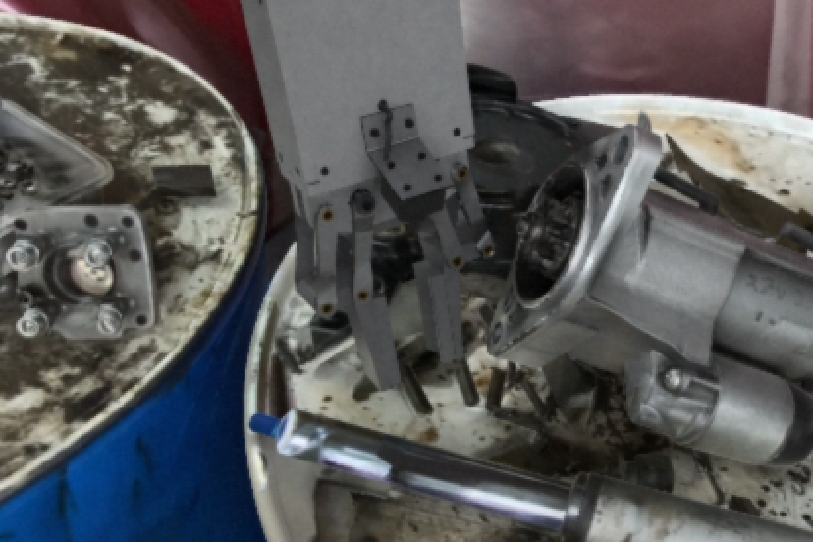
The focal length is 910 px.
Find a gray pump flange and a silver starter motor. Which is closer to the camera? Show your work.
Gray pump flange: pixel (99, 260), depth ≈ 49.9 cm
Silver starter motor: pixel (592, 273), depth ≈ 43.9 cm
Depths: 43.9 < 49.9
Answer: silver starter motor
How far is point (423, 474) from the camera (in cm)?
46.1
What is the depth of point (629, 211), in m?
0.433
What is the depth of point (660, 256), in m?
0.457
